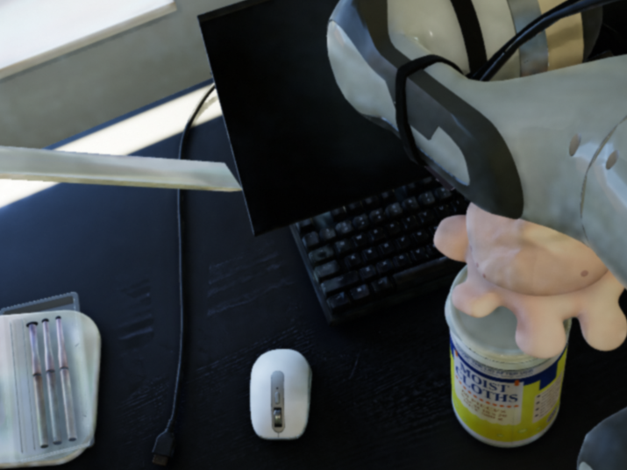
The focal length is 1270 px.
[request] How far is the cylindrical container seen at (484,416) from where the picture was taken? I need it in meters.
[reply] 1.20 m
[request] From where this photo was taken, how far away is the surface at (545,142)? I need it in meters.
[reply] 0.65 m
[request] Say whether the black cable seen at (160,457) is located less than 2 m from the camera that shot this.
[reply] yes
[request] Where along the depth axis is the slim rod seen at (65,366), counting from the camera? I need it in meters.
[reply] 1.33 m
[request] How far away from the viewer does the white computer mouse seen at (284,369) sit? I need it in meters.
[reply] 1.29 m
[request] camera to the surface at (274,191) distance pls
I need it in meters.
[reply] 1.25 m
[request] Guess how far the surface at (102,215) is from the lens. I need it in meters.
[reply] 1.45 m
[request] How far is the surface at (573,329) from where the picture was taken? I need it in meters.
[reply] 1.31 m
